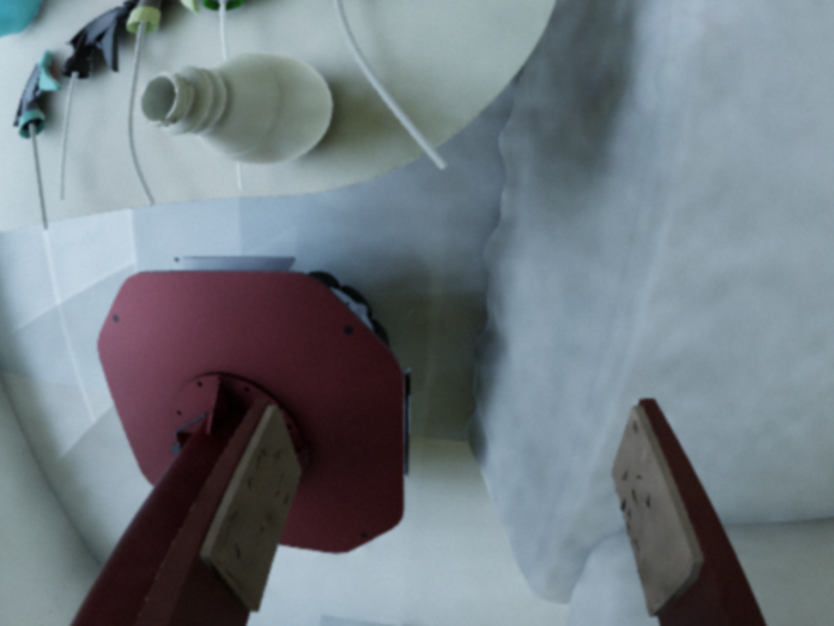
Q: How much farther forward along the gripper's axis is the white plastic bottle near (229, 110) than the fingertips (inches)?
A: 5.8 inches
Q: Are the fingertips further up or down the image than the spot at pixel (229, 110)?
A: down
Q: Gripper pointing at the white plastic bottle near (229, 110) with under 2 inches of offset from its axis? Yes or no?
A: no
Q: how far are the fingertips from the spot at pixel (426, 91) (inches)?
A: 11.1 inches
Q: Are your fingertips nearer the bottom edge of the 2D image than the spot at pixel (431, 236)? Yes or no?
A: yes
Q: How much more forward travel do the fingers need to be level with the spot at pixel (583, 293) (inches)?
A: 12.5 inches
